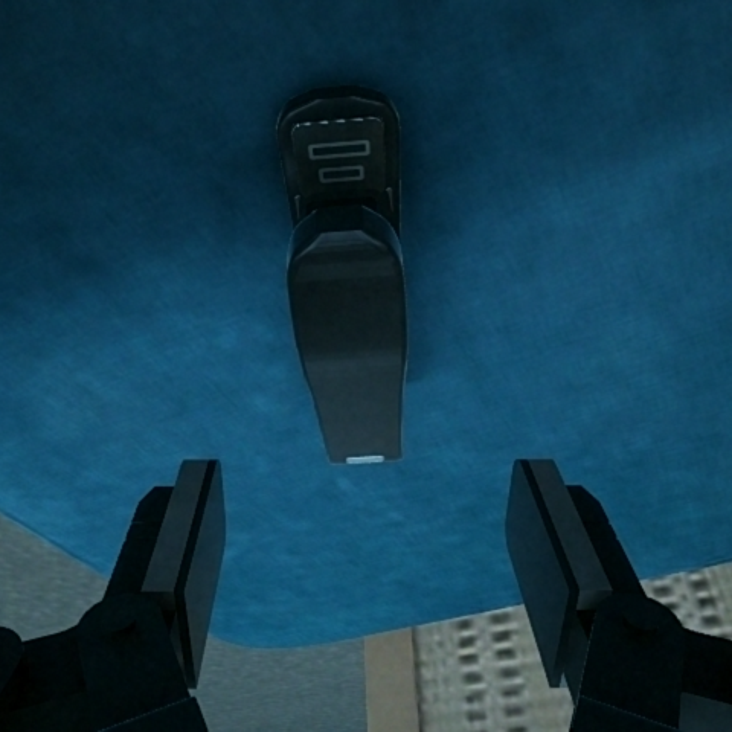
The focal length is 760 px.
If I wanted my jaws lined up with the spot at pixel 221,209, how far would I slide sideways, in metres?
0.040 metres to the left.

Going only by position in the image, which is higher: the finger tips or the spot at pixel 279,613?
The finger tips.

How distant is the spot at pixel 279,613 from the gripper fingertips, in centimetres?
About 31.3 centimetres.

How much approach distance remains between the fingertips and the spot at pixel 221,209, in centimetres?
About 9.8 centimetres.

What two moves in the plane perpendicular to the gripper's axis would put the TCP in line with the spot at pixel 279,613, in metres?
0.038 metres to the left / 0.240 metres down.

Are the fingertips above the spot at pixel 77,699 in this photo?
Yes.

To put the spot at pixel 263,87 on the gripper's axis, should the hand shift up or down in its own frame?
Up.

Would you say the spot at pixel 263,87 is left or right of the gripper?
Left.

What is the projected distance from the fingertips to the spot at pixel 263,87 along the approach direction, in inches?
About 3.4 inches.

